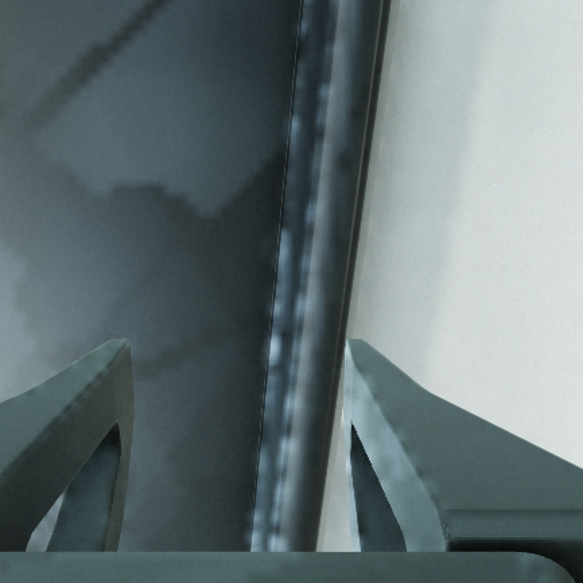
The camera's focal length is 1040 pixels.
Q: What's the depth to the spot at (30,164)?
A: The depth is 22.7 centimetres.
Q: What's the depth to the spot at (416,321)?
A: The depth is 23.8 centimetres.
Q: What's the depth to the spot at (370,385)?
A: The depth is 13.2 centimetres.
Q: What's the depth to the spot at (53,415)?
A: The depth is 11.8 centimetres.
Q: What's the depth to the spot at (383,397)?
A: The depth is 12.6 centimetres.
